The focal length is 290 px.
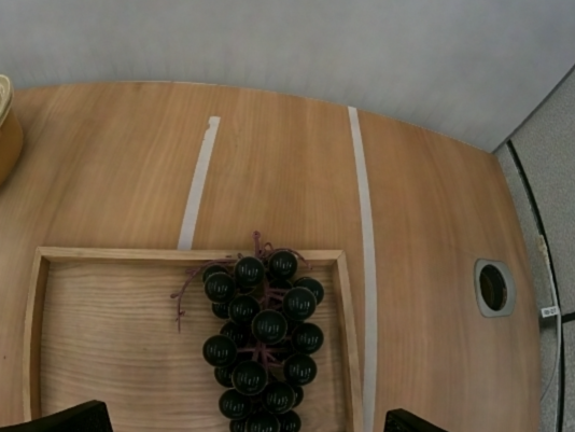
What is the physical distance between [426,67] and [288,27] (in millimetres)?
163

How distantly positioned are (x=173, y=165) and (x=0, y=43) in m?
0.341

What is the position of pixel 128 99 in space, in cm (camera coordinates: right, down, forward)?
(-18.8, -14.4, 29.4)

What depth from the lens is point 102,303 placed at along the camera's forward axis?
0.601 ft

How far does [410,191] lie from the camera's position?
0.305 meters

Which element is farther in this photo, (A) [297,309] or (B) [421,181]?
(B) [421,181]

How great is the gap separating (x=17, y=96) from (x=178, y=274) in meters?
0.398

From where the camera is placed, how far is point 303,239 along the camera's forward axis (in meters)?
0.252

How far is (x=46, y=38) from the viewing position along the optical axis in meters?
0.223

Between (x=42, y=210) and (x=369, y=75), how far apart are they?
15.09 inches

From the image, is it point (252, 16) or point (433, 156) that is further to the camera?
point (433, 156)

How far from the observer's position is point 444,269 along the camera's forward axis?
0.268 meters

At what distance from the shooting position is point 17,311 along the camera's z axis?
0.545 ft

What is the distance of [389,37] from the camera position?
0.256 m

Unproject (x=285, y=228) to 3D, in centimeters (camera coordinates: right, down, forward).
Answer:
(-0.1, 1.1, 25.4)

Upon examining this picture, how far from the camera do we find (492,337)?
243 mm

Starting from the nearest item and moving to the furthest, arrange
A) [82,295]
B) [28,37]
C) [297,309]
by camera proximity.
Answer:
[297,309] → [82,295] → [28,37]

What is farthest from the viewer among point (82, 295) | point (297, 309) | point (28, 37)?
point (28, 37)

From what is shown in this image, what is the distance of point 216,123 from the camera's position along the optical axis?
0.296 m

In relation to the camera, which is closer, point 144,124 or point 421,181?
point 144,124

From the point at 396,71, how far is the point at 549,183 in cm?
26.0

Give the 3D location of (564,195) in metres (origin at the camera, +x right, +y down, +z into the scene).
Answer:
(0.363, -0.034, 0.255)

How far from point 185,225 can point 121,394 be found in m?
0.149
